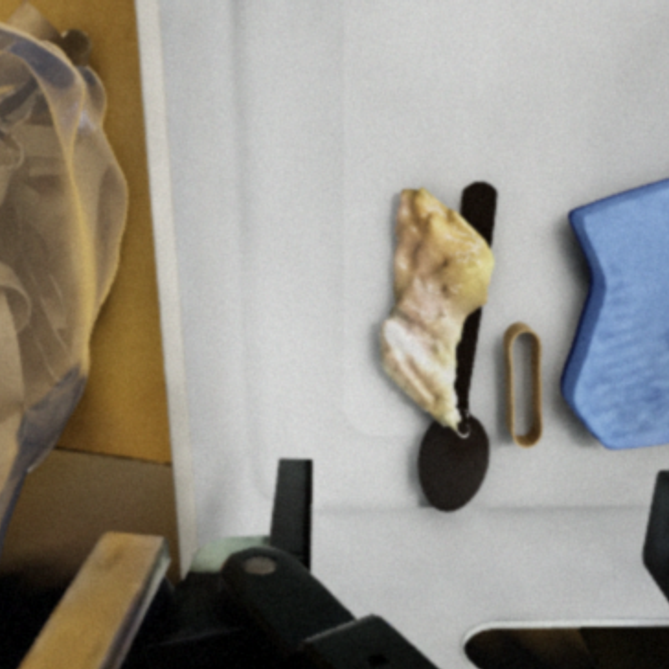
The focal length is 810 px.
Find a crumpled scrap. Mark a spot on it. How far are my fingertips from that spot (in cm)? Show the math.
Where the fingertips would meet: pixel (475, 492), depth: about 17.2 cm
Crumpled scrap: pixel (425, 304), depth: about 35.1 cm
Forward = object depth - fingertip depth = 35.1 - 17.2 = 17.9 cm
Right of the fingertips: about 1.3 cm
Down from the fingertips: about -6.0 cm
Total distance = sqrt(forward^2 + right^2 + down^2) = sqrt(17.9^2 + 1.3^2 + (-6.0)^2) = 18.9 cm
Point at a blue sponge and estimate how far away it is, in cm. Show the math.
Pixel: (636, 294)
Opposite edges: (650, 446), (656, 182)
Span in the image = sqrt((656 - 650)^2 + (446 - 182)^2) = 264 px
Actual span: about 11.5 cm
Distance = focal length * actual span / span in the image = 810 * 11.5 / 264 = 35.3 cm
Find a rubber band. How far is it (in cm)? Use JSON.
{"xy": [519, 328], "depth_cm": 35.6}
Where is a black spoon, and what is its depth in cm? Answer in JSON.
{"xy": [458, 473], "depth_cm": 37.5}
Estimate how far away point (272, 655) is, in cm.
10.4
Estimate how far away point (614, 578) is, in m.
0.348
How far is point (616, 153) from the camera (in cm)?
34.0
